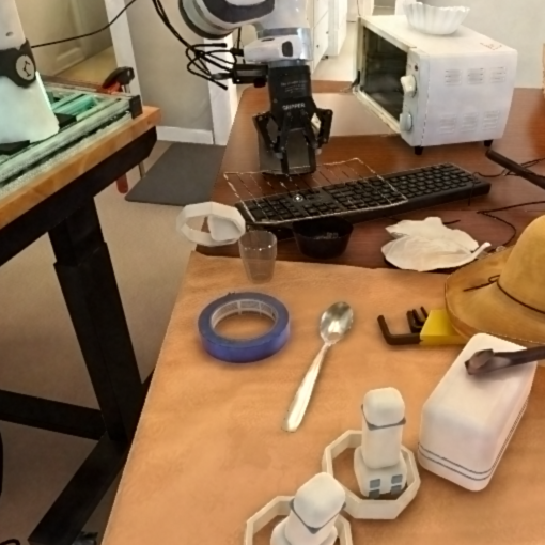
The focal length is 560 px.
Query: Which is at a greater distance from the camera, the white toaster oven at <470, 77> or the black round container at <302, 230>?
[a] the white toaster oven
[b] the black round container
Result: a
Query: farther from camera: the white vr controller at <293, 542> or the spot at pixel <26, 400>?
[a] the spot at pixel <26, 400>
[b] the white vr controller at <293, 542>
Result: a
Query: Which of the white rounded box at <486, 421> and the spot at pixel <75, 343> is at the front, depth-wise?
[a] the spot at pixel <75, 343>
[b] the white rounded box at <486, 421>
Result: b
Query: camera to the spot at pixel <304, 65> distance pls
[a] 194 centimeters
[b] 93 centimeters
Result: b
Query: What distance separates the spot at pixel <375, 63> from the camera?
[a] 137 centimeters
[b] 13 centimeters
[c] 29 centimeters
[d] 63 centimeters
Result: a
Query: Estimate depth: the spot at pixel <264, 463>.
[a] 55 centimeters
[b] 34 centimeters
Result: a
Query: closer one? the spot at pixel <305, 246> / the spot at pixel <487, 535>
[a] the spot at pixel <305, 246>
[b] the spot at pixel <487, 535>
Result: b
